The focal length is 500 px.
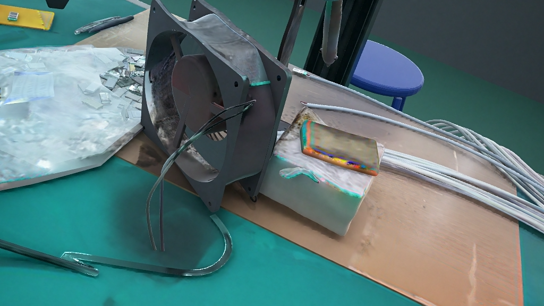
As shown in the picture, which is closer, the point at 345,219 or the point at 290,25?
the point at 290,25

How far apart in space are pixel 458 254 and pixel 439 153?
5.89 inches

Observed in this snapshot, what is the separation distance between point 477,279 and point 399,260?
64 millimetres

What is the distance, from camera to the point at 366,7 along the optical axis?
1006 millimetres

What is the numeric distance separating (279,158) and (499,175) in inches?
11.16

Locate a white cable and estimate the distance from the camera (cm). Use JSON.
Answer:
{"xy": [396, 123], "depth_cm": 55.2}

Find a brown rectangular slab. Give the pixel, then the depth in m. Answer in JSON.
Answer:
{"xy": [330, 139], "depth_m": 0.383}

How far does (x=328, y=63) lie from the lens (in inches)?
16.30

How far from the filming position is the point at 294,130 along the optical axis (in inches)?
15.40

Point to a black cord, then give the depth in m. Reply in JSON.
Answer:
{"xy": [69, 263], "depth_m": 0.303}

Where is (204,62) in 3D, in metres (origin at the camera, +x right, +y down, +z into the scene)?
(-0.046, -0.063, 0.349)

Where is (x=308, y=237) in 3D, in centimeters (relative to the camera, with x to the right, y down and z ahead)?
(2.8, 6.3, 37.8)

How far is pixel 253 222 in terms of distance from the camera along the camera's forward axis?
37.6 centimetres

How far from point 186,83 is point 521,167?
0.38 m

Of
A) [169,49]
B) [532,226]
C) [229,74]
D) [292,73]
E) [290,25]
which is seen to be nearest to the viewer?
[229,74]

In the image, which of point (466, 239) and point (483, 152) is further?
point (483, 152)

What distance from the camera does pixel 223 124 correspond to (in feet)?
1.18

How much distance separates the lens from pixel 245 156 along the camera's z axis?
1.124ft

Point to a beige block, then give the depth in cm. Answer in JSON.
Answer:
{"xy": [309, 189], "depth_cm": 36.5}

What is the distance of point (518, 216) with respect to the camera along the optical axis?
1.504 feet

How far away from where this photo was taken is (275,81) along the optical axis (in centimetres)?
32.7
